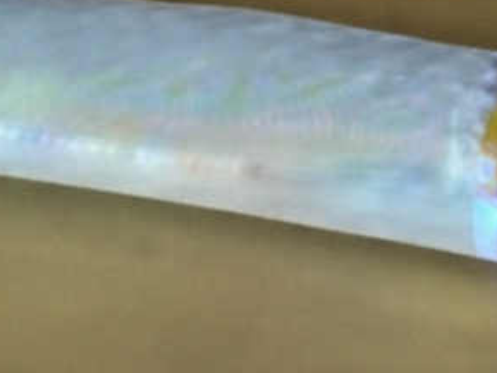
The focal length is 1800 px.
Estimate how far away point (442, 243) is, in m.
0.635
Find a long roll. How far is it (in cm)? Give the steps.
Pixel: (21, 95)
Opposite edges: (194, 204), (223, 7)
Apparent size = √((223 − 194)² + (204 − 7)²) = 199 px
Real size ≈ 7.4 cm
Distance from the camera = focal length × real size / apparent size = 1800 × 7.4 / 199 = 66.9 cm
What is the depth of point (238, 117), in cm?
64.3
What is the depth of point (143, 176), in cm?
65.5
